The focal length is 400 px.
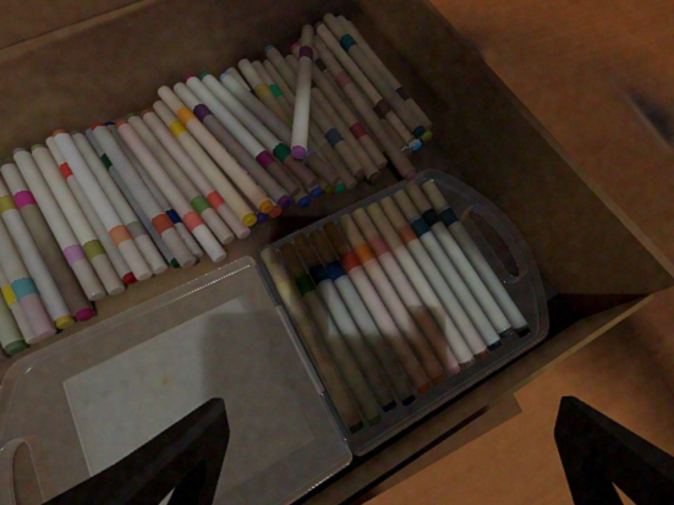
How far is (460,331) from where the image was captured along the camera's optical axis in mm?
253

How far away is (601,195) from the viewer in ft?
0.661

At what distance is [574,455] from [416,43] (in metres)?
0.264

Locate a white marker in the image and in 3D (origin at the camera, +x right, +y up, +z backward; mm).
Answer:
(363,286), at (19, -22, -260)

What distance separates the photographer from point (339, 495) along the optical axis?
7.51 inches

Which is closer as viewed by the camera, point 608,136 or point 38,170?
point 38,170

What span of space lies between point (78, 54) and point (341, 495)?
0.299 meters

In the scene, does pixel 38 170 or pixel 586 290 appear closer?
pixel 586 290

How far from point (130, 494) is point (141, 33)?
287mm

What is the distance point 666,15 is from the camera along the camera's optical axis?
104.2 centimetres

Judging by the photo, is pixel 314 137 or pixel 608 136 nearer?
pixel 314 137

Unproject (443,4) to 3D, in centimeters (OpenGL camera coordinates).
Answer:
(28.4, 65.4, -103.1)

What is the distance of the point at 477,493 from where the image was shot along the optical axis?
2.067ft

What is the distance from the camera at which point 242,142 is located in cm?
29.1

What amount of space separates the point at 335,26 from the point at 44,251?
0.834 ft

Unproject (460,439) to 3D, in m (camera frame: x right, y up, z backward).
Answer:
(0.077, -0.116, -0.243)

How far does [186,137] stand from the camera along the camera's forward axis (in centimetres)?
29.7

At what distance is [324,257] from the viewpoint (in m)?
0.268
